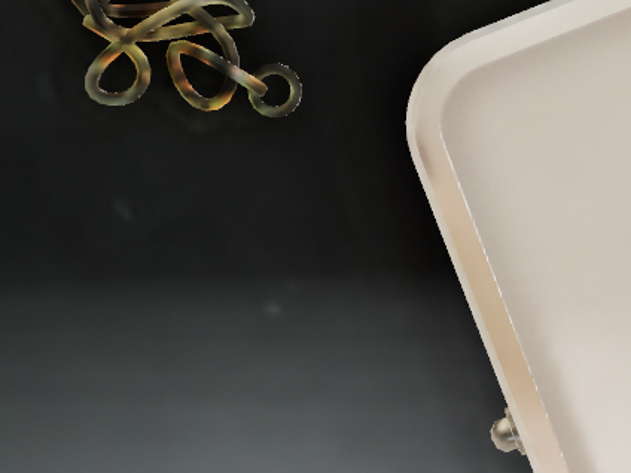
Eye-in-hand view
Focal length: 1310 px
Q1. How far is the tangled necklace at (93,5) from where the picture was taken?
A) 175 millimeters B) 89 millimeters
A1. A) 175 millimeters

Q2. In this picture, how far from the camera is point (27,371)?
A) 187 millimeters B) 116 millimeters C) 303 millimeters
A2. A) 187 millimeters

Q3. Quick one: depth of point (612,452)?
A) 514 millimeters B) 297 millimeters C) 172 millimeters
A3. C) 172 millimeters

